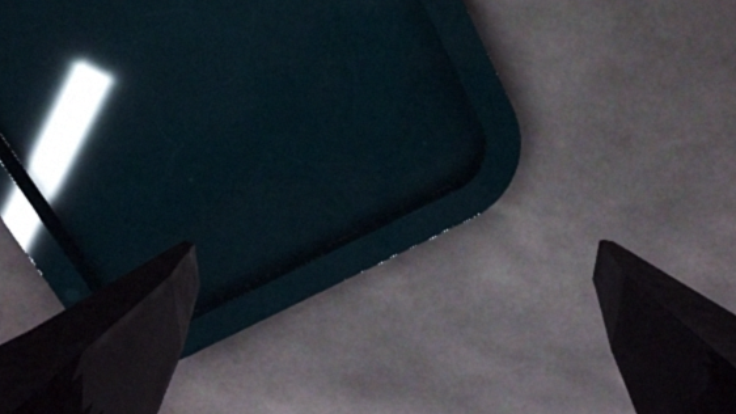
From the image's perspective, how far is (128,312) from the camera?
0.101 metres

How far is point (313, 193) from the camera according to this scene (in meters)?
0.207

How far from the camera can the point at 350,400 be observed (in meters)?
0.233

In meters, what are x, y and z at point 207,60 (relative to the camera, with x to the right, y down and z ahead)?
(-0.051, -0.047, 0.194)

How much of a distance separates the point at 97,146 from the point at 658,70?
0.608ft

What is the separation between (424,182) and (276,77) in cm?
5.9

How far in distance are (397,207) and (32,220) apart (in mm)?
119

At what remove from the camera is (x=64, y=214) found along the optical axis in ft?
0.694

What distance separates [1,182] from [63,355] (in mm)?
139

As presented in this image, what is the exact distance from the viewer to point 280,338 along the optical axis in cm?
22.6

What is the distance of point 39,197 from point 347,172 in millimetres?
102

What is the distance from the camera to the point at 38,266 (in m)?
0.211

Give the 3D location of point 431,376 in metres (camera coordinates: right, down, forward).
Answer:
(0.024, 0.062, 0.229)

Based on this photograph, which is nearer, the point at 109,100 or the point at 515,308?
the point at 109,100

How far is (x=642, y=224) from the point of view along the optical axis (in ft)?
0.684

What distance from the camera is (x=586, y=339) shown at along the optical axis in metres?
0.223

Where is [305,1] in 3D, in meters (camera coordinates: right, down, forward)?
(-0.019, -0.064, 0.187)

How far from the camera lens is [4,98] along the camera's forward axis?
0.200 m

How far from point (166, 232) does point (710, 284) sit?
192 mm
